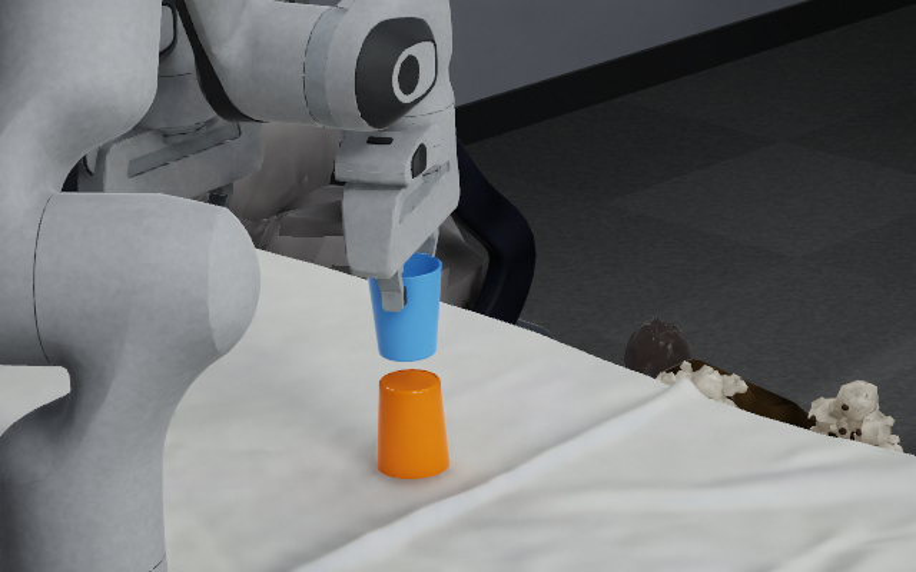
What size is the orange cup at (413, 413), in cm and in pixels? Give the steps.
Real size ≈ 9.6 cm
Endpoints: (413, 368), (413, 479)
Apparent size = 479 - 368 = 111 px
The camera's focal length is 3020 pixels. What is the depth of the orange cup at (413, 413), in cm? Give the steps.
Depth = focal length · real size / apparent size = 3020 · 9.6 / 111 = 261.2 cm
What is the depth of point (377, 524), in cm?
248.5
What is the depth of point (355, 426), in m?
2.691
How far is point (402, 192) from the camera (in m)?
2.422
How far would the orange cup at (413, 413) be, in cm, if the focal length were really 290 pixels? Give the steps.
Depth = focal length · real size / apparent size = 290 · 9.6 / 111 = 25.1 cm
